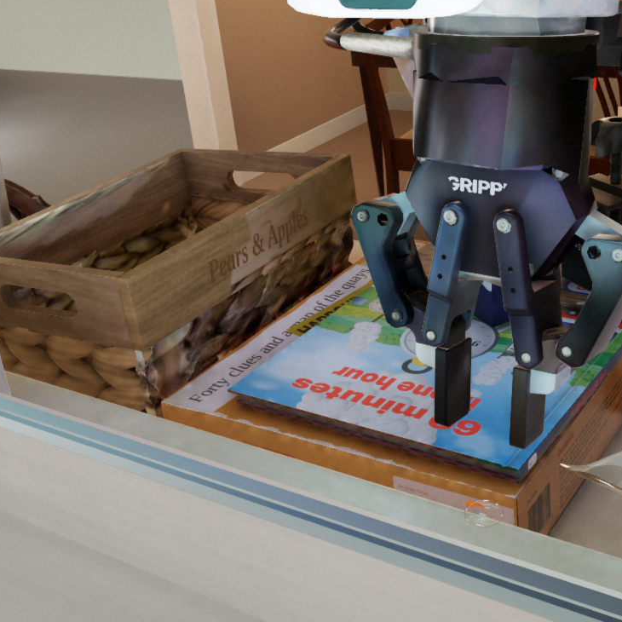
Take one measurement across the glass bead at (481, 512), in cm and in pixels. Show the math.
Physical size ≈ 1.8 cm
Edges: (464, 512), (503, 512)
Size in the image = 503 − 464 = 39 px
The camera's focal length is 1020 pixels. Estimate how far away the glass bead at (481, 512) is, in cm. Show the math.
Distance from the camera = focal length × physical size / size in the image = 1020 × 1.8 / 39 = 47.1 cm
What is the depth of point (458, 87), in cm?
39.1
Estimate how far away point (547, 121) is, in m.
0.390
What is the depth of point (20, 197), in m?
1.784
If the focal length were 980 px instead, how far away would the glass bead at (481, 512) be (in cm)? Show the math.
Distance from the camera = focal length × physical size / size in the image = 980 × 1.8 / 39 = 45.2 cm
